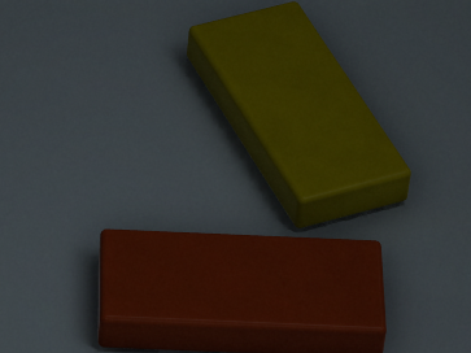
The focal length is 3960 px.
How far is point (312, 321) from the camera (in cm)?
59.1
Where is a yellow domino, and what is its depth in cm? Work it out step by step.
Location: (287, 72)
Edges: (245, 147), (350, 80)
Apparent size = sqrt((350 - 245)**2 + (147 - 80)**2) = 125 px
Real size ~ 2.1 cm
Depth = focal length * real size / apparent size = 3960 * 2.1 / 125 = 66.5 cm
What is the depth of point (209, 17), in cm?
64.8
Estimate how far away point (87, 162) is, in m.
0.622
